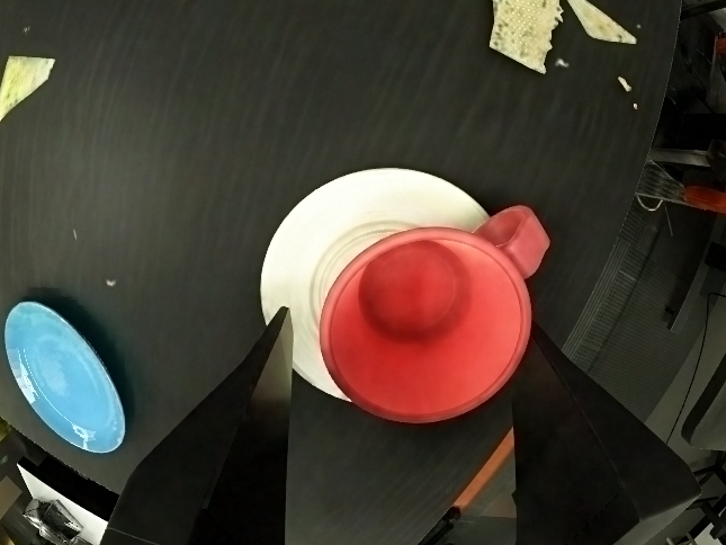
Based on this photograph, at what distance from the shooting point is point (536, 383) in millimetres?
90

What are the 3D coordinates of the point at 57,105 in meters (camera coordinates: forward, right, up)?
(0.112, -0.143, 0.079)

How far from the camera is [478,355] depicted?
0.362 feet

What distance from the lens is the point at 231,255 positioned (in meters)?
0.133

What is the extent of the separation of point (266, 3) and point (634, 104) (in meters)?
0.153

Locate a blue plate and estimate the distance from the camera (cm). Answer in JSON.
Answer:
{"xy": [55, 382], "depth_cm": 15.0}

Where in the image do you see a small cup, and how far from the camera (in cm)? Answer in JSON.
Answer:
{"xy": [464, 301], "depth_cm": 12.8}

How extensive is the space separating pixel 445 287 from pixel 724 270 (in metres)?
1.244

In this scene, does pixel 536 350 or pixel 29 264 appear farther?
pixel 29 264

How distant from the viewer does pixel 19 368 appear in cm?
14.4

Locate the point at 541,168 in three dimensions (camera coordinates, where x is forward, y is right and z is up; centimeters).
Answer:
(12.2, 6.8, 4.0)

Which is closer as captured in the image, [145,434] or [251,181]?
[251,181]

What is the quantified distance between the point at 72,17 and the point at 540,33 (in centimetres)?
20.6

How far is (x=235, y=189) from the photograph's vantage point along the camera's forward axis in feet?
0.412

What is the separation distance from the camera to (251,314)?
0.461 feet

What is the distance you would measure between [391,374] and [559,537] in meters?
0.074

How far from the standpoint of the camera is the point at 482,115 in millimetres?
117

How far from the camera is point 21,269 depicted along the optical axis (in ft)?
0.444

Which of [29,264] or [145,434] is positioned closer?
[29,264]

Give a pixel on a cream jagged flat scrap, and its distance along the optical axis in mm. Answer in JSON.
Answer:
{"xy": [520, 37], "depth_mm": 104}
